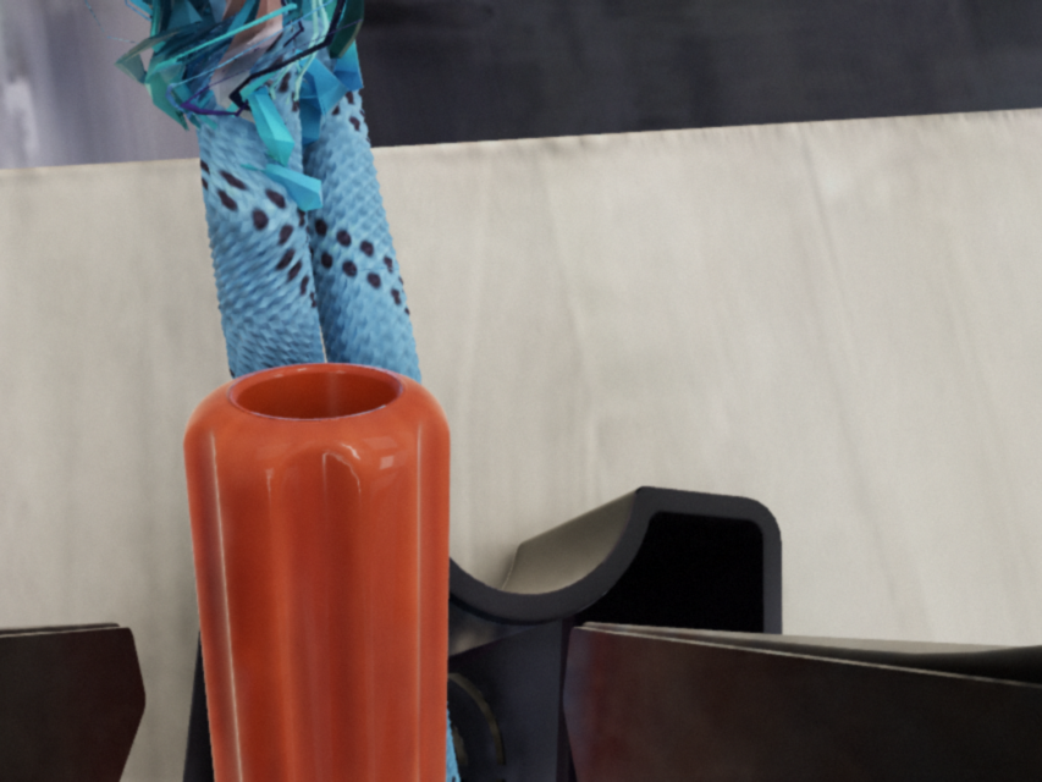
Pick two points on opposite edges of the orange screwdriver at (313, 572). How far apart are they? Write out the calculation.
Real span ≈ 2.8 cm
Edges: (194, 572), (448, 572)
Apparent span = 448 - 194 = 254 px
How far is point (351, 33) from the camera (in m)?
0.115
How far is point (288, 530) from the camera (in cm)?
8.5
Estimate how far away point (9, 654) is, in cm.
6.5
